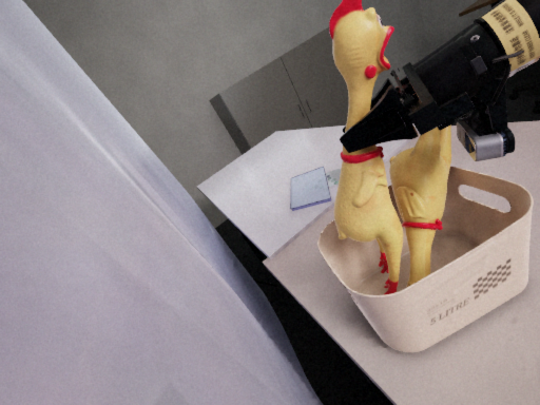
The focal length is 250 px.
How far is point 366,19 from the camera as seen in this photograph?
22.7 cm

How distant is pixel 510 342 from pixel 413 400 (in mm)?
138

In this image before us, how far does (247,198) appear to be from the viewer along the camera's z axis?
108.0 cm

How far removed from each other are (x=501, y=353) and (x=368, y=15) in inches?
15.96

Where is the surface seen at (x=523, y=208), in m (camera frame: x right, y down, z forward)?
(0.308, 0.007, 0.305)

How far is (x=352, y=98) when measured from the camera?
0.27m

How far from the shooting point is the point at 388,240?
12.33 inches

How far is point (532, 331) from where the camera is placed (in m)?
0.30

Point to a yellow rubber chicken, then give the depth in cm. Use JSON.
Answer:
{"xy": [354, 210], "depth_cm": 30.7}

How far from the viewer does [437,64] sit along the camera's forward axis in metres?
0.23

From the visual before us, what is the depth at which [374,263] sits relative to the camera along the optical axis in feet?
1.54

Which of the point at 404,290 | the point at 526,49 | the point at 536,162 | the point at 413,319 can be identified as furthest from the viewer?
the point at 536,162

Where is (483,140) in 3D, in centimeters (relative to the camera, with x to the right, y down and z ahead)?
(20.1, -5.8, 23.7)

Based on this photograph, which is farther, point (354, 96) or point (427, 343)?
point (427, 343)

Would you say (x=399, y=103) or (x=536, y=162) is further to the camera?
(x=536, y=162)

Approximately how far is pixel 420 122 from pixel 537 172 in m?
0.48

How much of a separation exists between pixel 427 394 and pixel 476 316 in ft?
0.38

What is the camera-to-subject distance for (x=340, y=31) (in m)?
0.24
